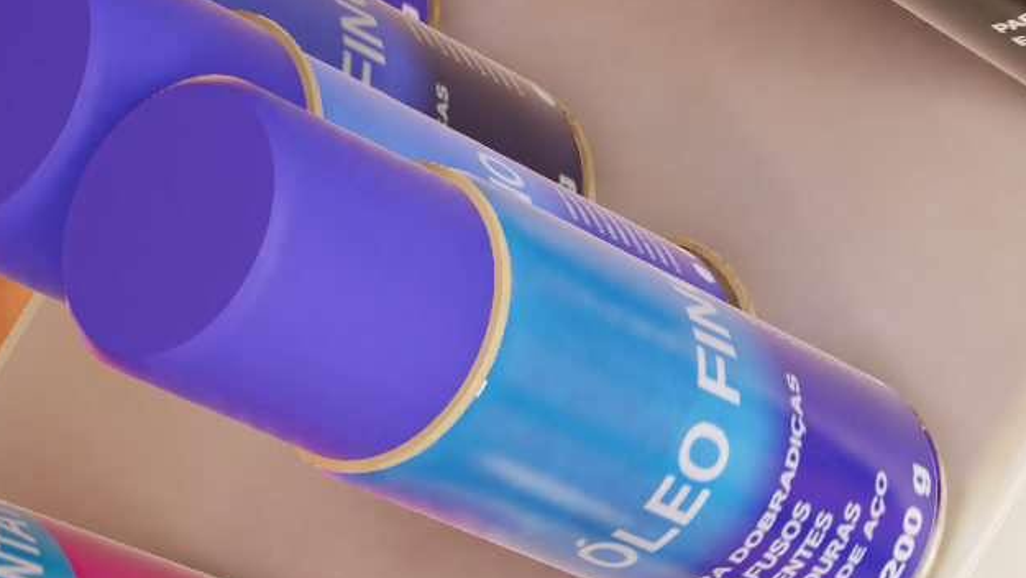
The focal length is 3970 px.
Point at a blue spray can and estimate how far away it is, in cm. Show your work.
Pixel: (642, 491)
Opposite edges: (575, 574), (705, 292)
Apparent span = √((705 - 575)² + (574 - 292)²) = 311 px
Real span ≈ 5.5 cm
Distance from the camera = focal length × real span / apparent span = 3970 × 5.5 / 311 = 70.2 cm
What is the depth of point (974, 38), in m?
0.721
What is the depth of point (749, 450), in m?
0.705
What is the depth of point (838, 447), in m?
0.726
